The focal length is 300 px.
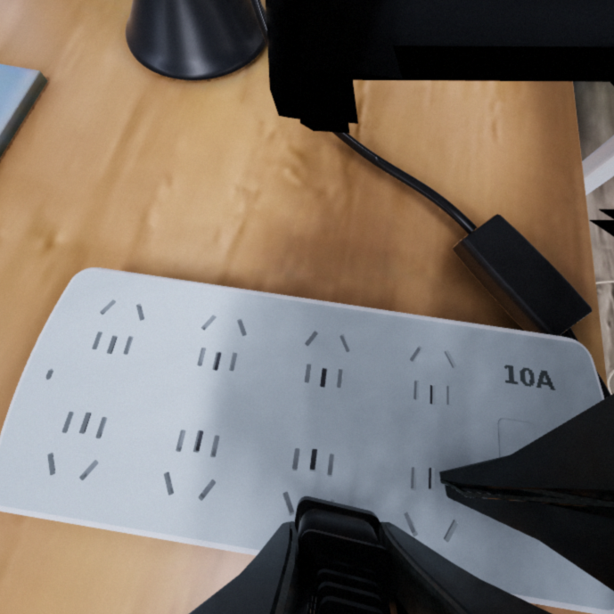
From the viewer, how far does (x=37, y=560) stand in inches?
4.89

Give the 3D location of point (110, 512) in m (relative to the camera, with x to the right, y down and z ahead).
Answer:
(-0.067, 0.070, 0.103)

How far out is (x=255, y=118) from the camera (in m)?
0.192

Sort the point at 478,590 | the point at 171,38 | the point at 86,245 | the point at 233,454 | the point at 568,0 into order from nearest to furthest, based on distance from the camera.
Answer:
the point at 568,0
the point at 478,590
the point at 233,454
the point at 86,245
the point at 171,38

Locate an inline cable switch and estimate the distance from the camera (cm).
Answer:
[529, 275], 14.7 cm

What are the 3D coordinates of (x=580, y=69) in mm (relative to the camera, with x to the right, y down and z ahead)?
(16, -14, 18)

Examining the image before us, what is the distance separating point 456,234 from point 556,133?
0.359 ft

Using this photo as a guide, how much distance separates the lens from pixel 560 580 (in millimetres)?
104

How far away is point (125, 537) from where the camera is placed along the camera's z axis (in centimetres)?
12.8

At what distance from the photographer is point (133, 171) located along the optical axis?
17.7cm

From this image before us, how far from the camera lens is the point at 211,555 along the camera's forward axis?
0.127m

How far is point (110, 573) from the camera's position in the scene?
4.89 inches

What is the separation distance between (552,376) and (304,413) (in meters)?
0.099

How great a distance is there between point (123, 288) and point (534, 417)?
0.171 m

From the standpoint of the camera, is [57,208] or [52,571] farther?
[57,208]

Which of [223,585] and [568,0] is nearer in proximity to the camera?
[568,0]

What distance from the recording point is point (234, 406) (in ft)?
0.374

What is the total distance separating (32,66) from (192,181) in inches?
5.97
